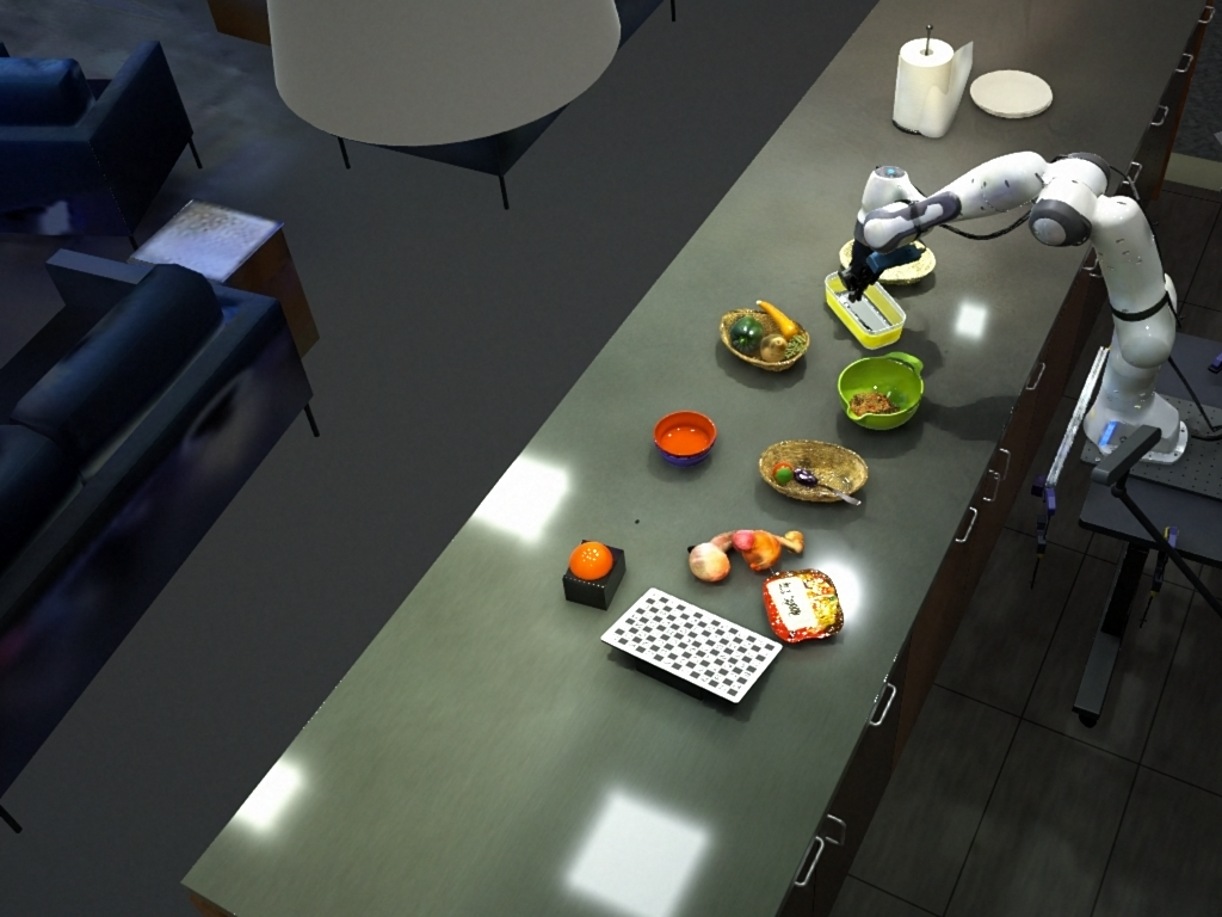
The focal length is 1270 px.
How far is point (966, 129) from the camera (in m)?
3.642
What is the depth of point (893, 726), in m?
2.935
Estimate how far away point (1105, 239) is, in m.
2.519
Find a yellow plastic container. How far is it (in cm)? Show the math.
Location: (880, 311)
Opposite edges: (844, 323), (883, 289)
Size in the image = √((883 − 844)² + (323 − 289)²) = 52 px
True size ≈ 12.8 cm
Depth = focal length × true size ÷ size in the image = 1270 × 12.8 ÷ 52 = 312.6 cm
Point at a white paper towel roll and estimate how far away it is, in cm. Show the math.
Location: (927, 79)
Opposite edges: (910, 134), (941, 42)
Size in the image = √((941 − 910)² + (134 − 42)²) = 97 px
True size ≈ 26.1 cm
Depth = focal length × true size ÷ size in the image = 1270 × 26.1 ÷ 97 = 341.7 cm
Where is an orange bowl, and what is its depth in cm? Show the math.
Location: (691, 439)
Opposite edges: (653, 434), (715, 434)
Size in the image = 715 − 653 = 62 px
True size ≈ 13.9 cm
Depth = focal length × true size ÷ size in the image = 1270 × 13.9 ÷ 62 = 284.7 cm
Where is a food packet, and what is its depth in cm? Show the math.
Location: (809, 595)
Opposite edges: (767, 610), (840, 597)
Size in the image = √((840 − 767)² + (610 − 597)²) = 74 px
True size ≈ 14.8 cm
Depth = focal length × true size ÷ size in the image = 1270 × 14.8 ÷ 74 = 254.0 cm
